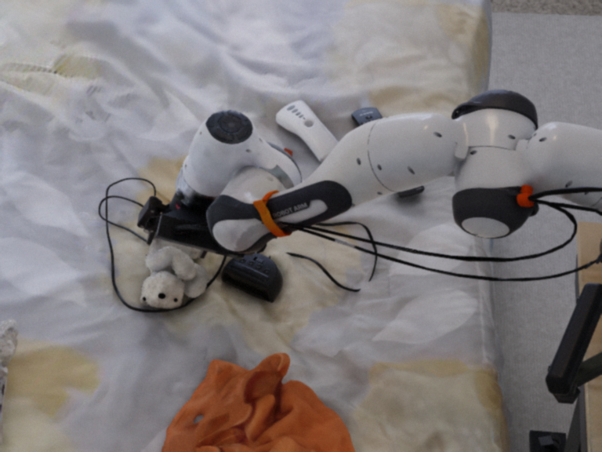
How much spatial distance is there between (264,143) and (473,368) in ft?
1.689

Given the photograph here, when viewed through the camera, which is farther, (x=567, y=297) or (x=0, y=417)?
(x=567, y=297)

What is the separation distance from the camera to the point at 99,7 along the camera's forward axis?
3.560m

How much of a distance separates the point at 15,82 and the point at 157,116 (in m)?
0.266

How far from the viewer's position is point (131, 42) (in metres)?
3.505

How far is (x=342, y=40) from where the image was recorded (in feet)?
11.624

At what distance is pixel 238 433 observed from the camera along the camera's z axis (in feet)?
9.320

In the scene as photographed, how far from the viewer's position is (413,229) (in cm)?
325.5

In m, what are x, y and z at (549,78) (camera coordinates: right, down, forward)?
(0.581, -0.344, 4.453)

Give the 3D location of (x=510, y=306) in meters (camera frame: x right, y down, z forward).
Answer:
(0.443, 0.170, 4.017)

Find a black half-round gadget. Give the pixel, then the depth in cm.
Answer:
(252, 271), 315.0 cm

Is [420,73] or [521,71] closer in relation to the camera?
[420,73]

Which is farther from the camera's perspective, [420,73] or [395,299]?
[420,73]

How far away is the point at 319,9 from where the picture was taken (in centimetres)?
360.5

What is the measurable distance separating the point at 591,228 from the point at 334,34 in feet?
2.127

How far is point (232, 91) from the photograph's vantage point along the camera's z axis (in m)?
3.442

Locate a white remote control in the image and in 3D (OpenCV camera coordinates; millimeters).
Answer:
(316, 132), at (27, -165, 3353)

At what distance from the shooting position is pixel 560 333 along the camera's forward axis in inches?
156.50

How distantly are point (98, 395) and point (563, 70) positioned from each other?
1845mm
